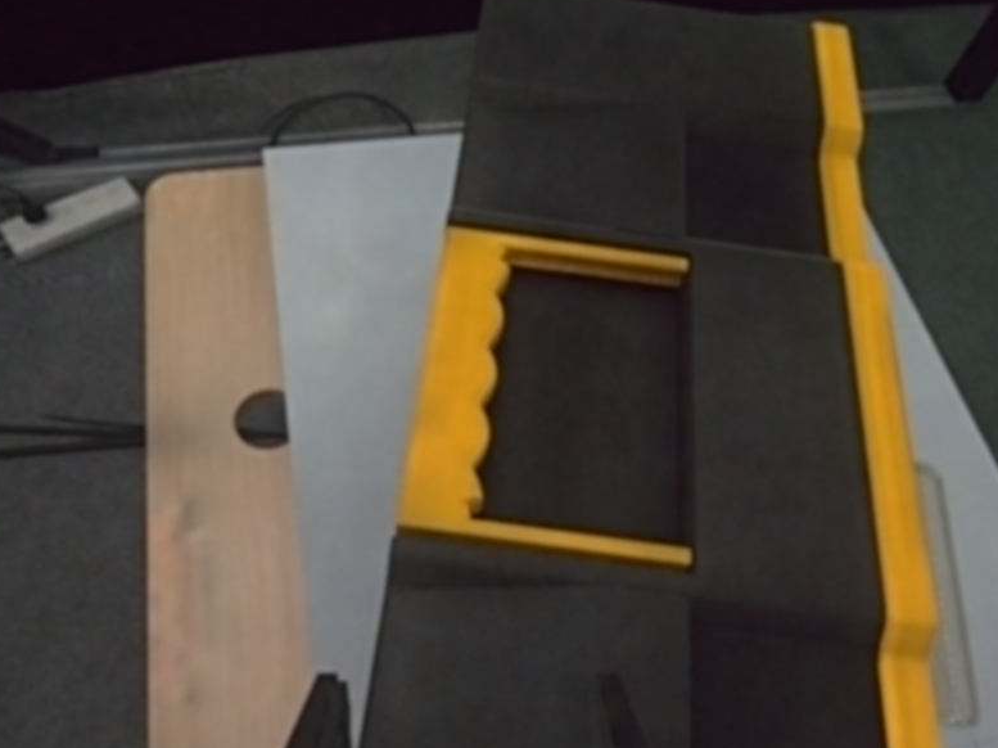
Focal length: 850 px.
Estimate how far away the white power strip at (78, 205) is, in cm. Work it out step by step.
Physical span ≈ 21.5 cm
Edges: (4, 236), (128, 185)
Span in pixels = √((128 − 4)² + (236 − 185)²) = 134 px
Depth = focal length × physical span ÷ span in pixels = 850 × 21.5 ÷ 134 = 136.4 cm
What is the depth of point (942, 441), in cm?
63.0
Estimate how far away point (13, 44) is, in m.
1.48
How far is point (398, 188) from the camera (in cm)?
71.0
